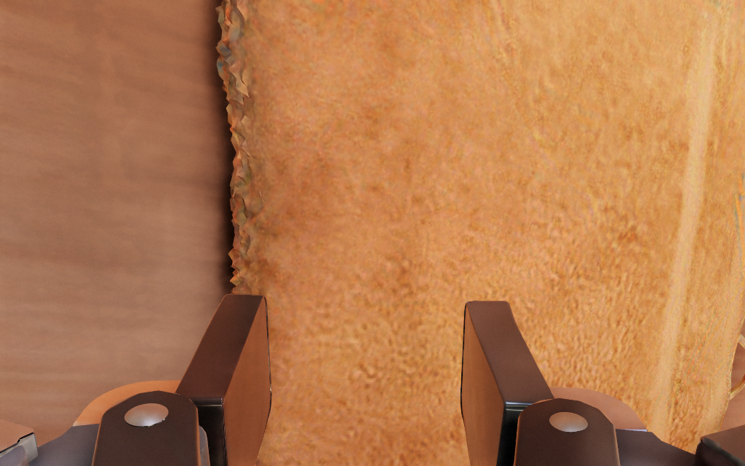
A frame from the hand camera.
pixel x=354, y=451 depth along approach from fingertips (centimetres): 4.2
pixel x=124, y=251 range from camera (centimetres): 15.9
pixel x=430, y=271 fingertip range (centimetres): 5.5
pixel x=354, y=451 horizontal offset from tool tip (centimetres; count right as positive): -0.3
side shift to align with pixel x=124, y=251 (centimetres; use signs: + is right): -4.9
